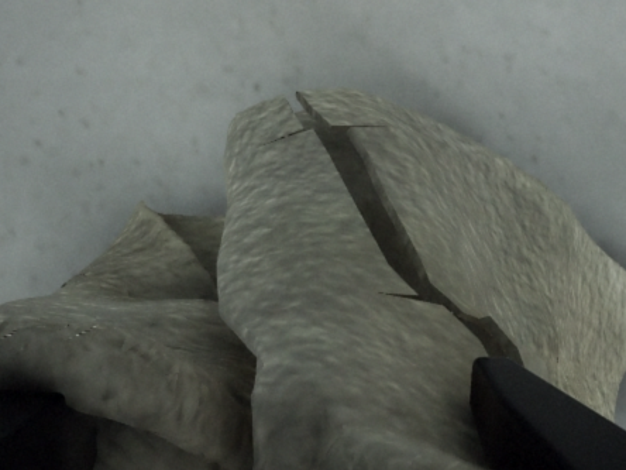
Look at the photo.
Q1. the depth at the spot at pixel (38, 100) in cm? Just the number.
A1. 22.4

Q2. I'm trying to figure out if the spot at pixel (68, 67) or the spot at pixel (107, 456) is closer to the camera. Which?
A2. spot at pixel (107, 456)

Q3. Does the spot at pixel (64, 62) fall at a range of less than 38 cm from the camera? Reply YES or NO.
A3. YES.

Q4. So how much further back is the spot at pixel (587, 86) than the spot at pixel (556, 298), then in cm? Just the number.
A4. 5.6

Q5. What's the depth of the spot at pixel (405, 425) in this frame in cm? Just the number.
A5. 8.7

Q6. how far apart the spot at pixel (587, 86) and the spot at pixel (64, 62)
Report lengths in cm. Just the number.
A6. 14.9

